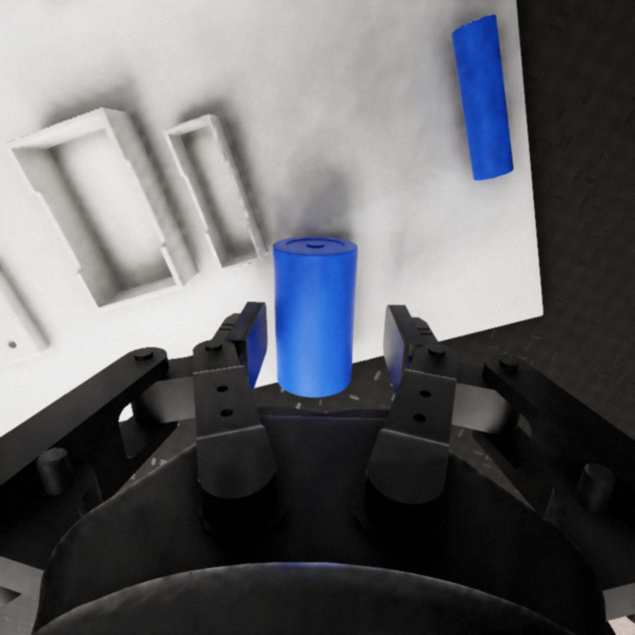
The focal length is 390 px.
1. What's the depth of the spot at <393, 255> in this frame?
16.8 centimeters
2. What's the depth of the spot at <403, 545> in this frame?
5.8 centimeters
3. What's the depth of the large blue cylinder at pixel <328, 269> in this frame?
13.8 centimeters
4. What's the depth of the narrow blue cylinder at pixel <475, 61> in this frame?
12.9 centimeters
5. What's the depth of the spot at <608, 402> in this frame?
20.3 centimeters
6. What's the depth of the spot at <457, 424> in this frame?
11.3 centimeters
